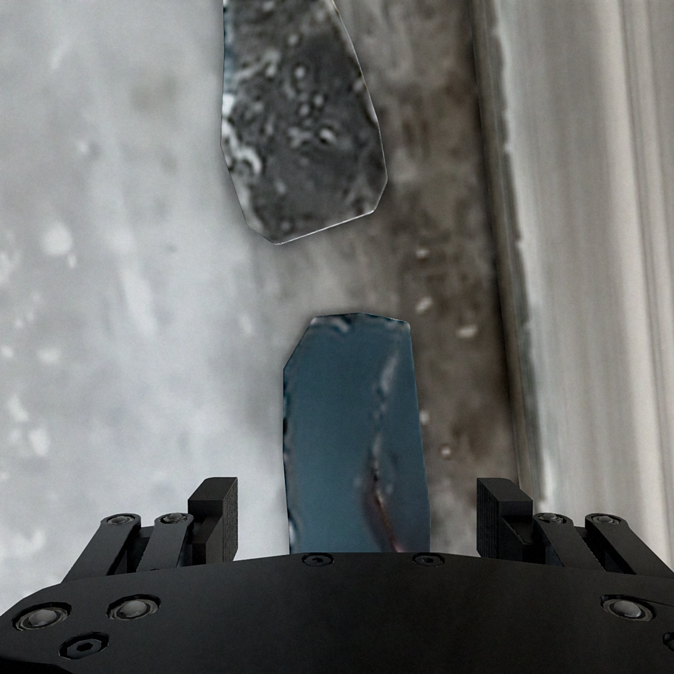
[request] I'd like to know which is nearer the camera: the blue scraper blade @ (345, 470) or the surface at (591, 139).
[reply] surface at (591, 139)
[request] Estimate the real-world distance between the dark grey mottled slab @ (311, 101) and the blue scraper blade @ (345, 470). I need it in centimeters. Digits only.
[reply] 10.9
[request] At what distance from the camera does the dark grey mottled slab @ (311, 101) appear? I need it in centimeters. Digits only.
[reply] 15.2
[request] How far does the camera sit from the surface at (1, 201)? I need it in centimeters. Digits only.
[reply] 17.7
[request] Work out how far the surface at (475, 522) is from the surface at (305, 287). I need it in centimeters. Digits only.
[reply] 9.0
